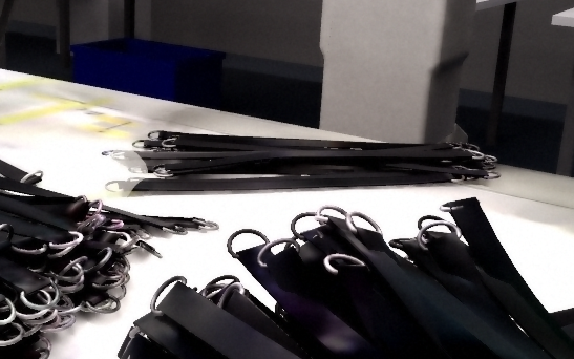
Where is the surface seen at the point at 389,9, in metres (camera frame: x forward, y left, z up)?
(1.150, -0.142, 0.233)

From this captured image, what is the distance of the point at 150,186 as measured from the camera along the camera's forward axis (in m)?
0.78

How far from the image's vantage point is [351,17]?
3.872 ft

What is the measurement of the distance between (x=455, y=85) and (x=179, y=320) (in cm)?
93.5

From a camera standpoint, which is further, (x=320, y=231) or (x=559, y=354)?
(x=320, y=231)

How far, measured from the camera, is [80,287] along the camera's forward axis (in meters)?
0.55

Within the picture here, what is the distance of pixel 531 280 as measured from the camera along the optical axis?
64.6 cm

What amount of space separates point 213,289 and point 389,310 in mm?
129

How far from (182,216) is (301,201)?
0.12 m

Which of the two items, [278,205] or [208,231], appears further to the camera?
[278,205]

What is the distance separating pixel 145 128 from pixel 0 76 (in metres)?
0.36

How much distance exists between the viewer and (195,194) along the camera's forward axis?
78.9cm

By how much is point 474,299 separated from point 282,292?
0.309ft

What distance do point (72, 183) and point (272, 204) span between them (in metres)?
0.19

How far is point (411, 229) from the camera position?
0.74m

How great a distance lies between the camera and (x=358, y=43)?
1185 mm

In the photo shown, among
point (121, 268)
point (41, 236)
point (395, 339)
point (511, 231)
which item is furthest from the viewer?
point (511, 231)

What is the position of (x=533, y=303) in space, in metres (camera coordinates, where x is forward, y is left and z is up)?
(0.418, -0.123, -0.062)

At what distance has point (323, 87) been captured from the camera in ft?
4.03

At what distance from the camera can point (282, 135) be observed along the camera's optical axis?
101.8 cm

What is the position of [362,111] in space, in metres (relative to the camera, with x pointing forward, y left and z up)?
(1.207, -0.109, 0.098)

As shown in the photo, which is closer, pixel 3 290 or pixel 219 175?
pixel 3 290

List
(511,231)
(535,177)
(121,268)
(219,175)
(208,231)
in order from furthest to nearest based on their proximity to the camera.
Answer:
(535,177) → (219,175) → (511,231) → (208,231) → (121,268)
